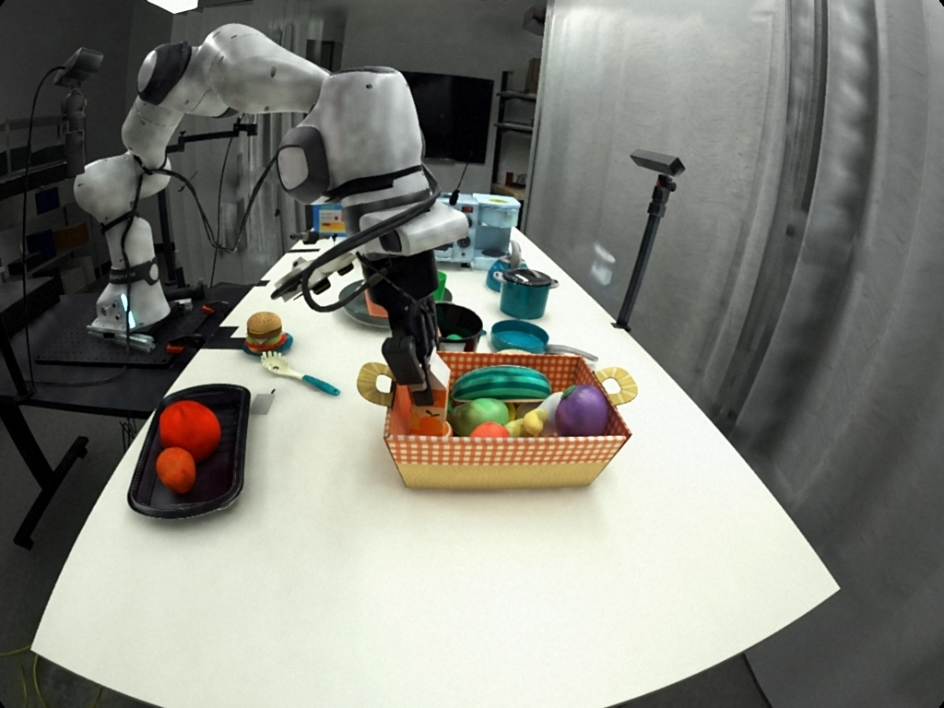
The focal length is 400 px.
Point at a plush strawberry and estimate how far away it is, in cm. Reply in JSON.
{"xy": [181, 471], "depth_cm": 35.4}
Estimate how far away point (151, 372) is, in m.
0.634
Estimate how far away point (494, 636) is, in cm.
29.3
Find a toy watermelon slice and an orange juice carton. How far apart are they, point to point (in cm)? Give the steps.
Toy watermelon slice: pixel (522, 388), depth ≈ 49.9 cm
Orange juice carton: pixel (429, 423), depth ≈ 46.5 cm
Offset in the image plane ≈ 11.9 cm
Depth offset = 49.9 - 46.5 = 3.4 cm
Straight-line distance = sqrt(offset in the image plane^2 + depth offset^2) = sqrt(11.9^2 + 3.4^2) = 12.4 cm
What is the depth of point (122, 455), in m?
1.260
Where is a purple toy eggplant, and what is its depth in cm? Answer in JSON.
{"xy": [575, 416], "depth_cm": 42.1}
